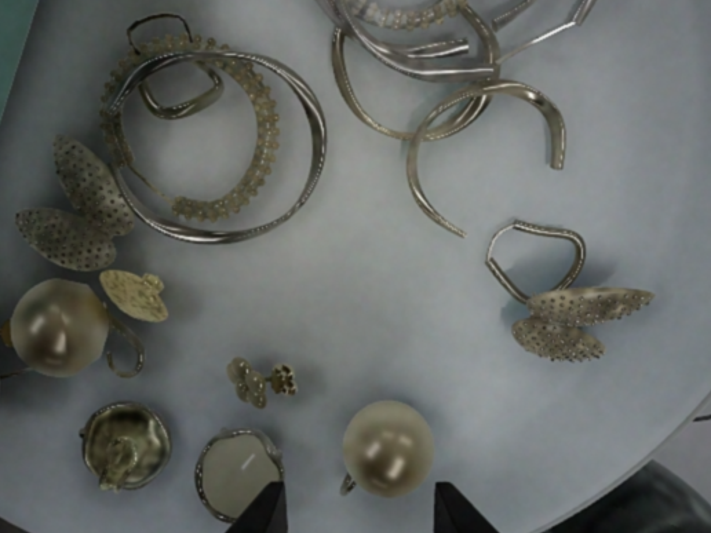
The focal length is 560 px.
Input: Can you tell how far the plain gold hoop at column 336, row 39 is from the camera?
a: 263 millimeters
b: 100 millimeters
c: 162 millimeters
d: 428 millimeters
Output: b
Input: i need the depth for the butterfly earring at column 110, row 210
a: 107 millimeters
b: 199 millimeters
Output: a
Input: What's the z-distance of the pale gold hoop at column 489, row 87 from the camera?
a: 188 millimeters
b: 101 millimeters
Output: b
